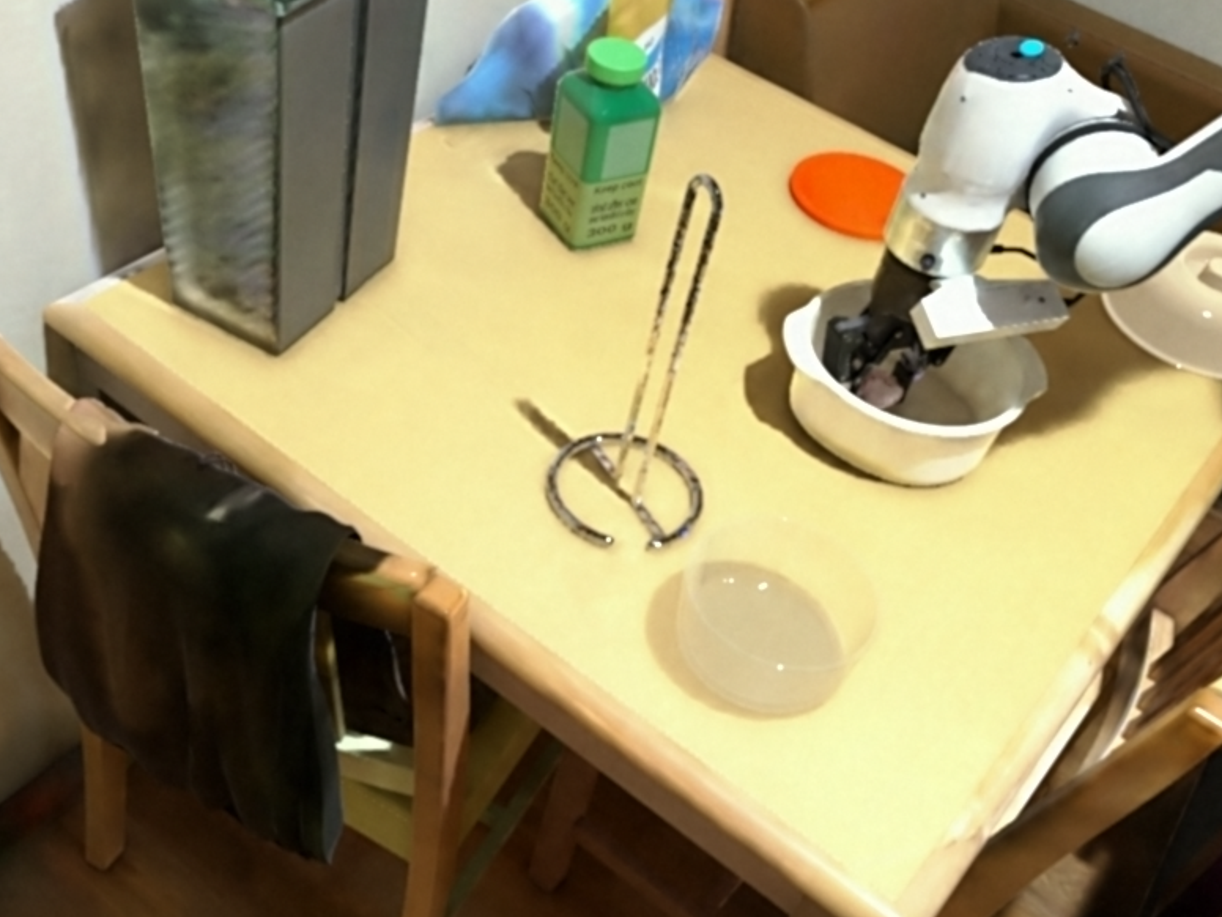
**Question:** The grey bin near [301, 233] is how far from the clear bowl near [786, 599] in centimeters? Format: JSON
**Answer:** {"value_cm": 50.7}

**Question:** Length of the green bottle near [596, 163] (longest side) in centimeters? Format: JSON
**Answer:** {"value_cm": 16.8}

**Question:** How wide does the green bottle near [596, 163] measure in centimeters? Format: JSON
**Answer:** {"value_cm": 10.5}

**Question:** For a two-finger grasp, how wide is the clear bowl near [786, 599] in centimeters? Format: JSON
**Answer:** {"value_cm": 14.6}

